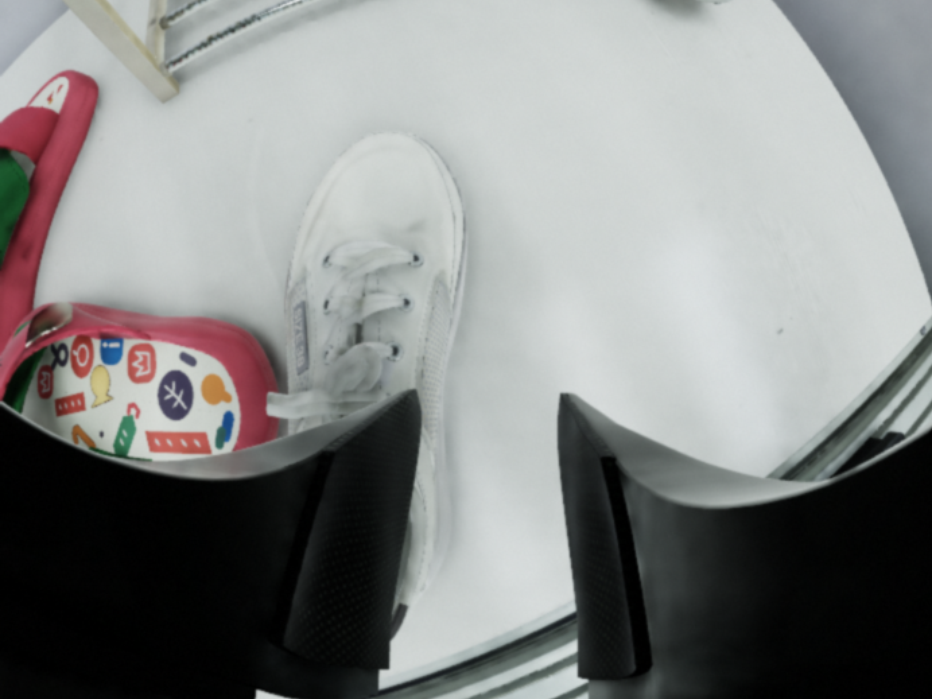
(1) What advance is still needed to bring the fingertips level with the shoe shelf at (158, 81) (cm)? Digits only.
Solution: 18.7
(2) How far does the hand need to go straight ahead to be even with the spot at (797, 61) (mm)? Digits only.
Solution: 305
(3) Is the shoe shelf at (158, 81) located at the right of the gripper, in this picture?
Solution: no
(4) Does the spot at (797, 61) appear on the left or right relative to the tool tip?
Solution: right
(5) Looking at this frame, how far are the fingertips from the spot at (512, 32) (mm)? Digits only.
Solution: 256
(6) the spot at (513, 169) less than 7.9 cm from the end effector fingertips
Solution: no
